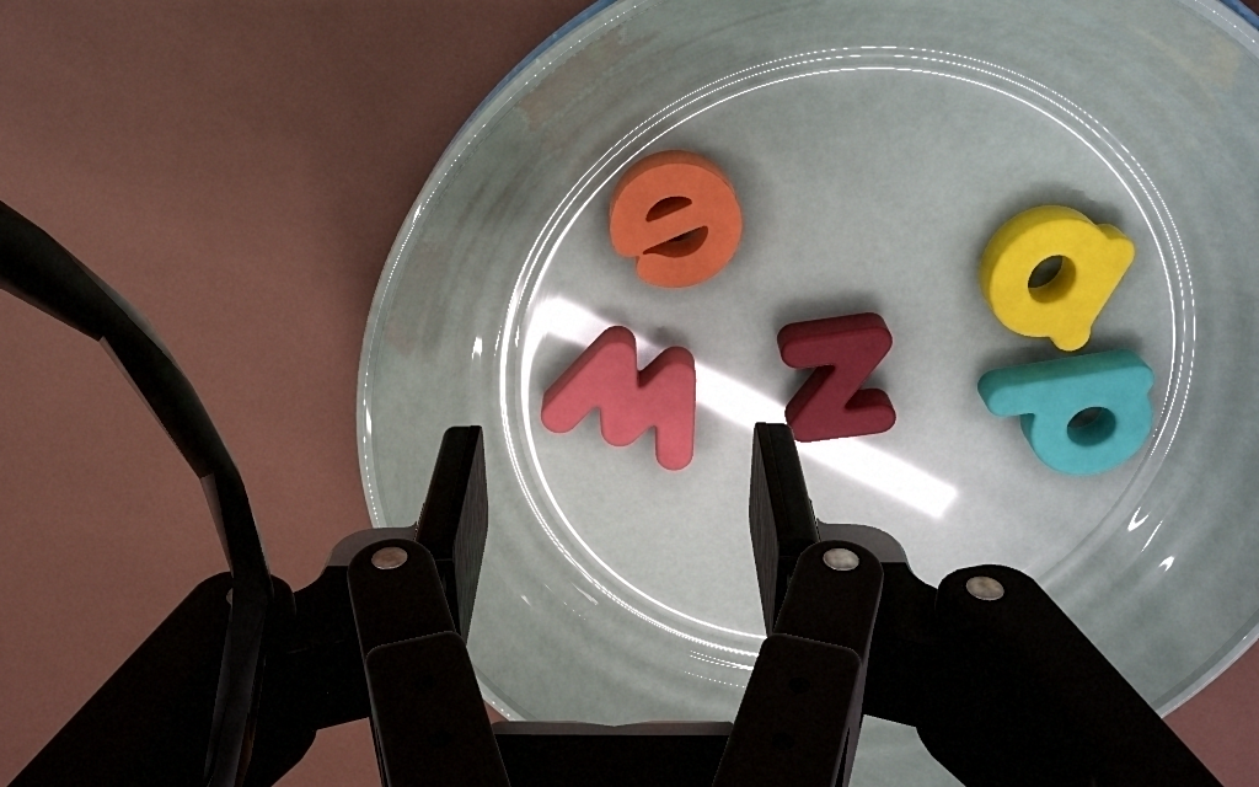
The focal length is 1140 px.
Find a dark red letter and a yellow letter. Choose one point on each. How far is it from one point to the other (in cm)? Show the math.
Dark red letter: pixel (855, 412), depth ≈ 23.7 cm
Yellow letter: pixel (1055, 310), depth ≈ 22.6 cm
Gap across the image ≈ 4.3 cm
Depth gap = 23.7 − 22.6 = 1.1 cm
Total distance = √(gap across the image² + depth gap²) = √(4.3² + 1.1²) = 4.4 cm
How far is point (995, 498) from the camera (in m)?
0.258
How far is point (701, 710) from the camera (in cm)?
27.3
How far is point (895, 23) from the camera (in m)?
0.204
